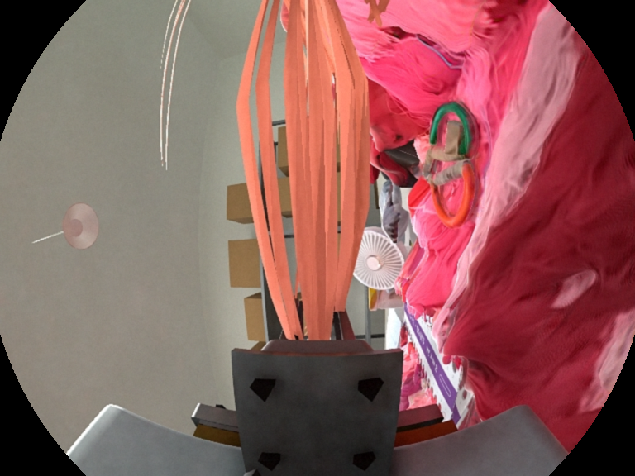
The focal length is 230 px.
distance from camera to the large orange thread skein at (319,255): 8 centimeters
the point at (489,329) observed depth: 10 centimeters
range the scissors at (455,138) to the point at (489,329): 15 centimeters
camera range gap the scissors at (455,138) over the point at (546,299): 8 centimeters
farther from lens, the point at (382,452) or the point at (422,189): the point at (422,189)
